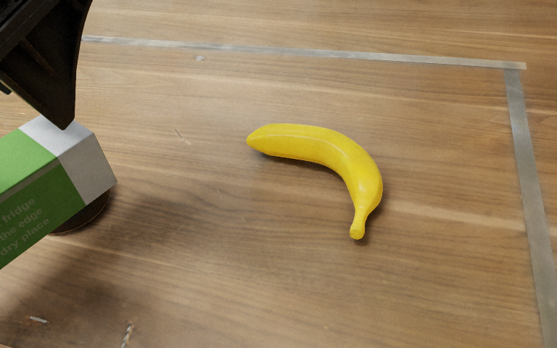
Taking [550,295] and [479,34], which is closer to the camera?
[550,295]

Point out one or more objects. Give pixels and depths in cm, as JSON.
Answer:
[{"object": "toy banana", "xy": [281, 135], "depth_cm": 44.7}]

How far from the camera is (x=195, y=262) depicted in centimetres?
39.1

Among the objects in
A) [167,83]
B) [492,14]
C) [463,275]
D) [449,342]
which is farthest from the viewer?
[492,14]

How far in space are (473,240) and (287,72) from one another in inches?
12.82

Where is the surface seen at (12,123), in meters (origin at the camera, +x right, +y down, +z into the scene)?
(-0.343, -0.065, 0.558)

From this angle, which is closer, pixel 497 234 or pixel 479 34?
pixel 497 234

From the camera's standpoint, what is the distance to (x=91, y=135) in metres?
0.34

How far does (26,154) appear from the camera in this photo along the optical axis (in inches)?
12.87

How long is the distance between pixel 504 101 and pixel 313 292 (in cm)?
33.5

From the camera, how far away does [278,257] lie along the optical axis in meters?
0.39

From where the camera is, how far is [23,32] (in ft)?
0.76

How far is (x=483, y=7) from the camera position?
0.67 meters

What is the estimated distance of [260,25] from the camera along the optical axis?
0.69m

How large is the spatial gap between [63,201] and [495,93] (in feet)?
1.58

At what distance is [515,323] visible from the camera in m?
0.33

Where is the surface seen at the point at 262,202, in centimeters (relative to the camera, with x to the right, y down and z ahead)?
(-1.6, 2.9, 43.3)

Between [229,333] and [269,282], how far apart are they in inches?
2.12
